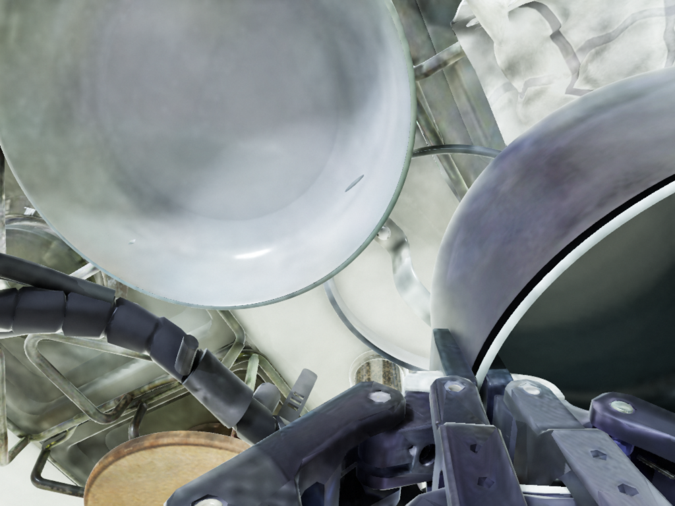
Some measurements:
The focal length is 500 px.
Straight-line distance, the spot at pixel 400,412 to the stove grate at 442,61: 0.178m.
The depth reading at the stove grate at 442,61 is 0.233m.
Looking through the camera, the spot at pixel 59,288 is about 0.119m away.
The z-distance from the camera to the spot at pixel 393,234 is 0.278m.
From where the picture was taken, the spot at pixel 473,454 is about 0.088m away.
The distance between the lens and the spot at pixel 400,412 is 0.111m.
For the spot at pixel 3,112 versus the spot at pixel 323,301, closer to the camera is the spot at pixel 3,112.
